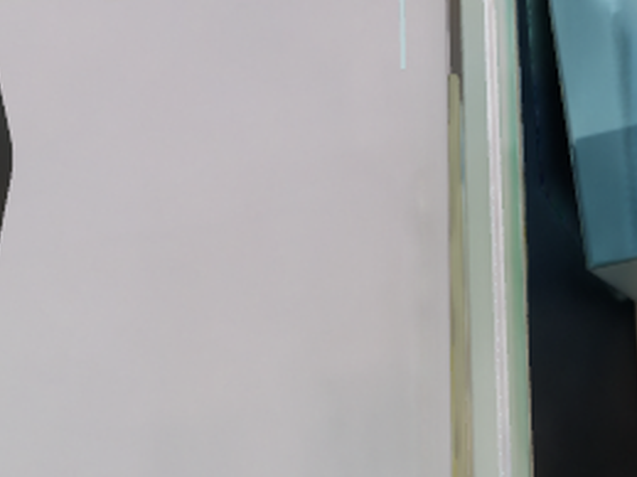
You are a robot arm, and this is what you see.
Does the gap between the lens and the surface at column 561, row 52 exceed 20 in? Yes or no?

no

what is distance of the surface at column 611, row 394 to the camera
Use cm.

34.3 cm

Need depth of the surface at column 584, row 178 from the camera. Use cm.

32.0 cm

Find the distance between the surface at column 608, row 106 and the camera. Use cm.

32.1 cm

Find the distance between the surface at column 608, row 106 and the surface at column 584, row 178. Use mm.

15 mm

